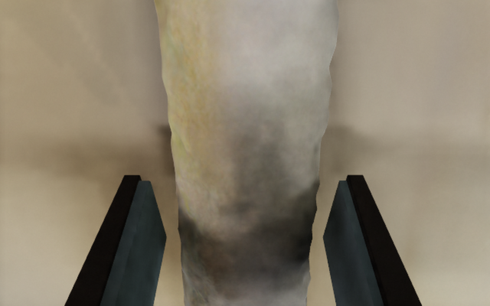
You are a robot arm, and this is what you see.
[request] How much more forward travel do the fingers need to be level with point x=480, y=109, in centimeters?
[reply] Point x=480, y=109: 3.1 centimeters.
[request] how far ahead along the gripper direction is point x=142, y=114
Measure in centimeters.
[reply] 3.0 centimeters.
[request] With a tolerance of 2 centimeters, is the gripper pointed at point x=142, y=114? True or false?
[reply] False.
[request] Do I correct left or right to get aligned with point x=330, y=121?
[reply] From what I can see, right.
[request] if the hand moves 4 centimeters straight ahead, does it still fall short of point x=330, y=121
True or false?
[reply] False.
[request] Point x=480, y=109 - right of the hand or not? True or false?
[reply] True.
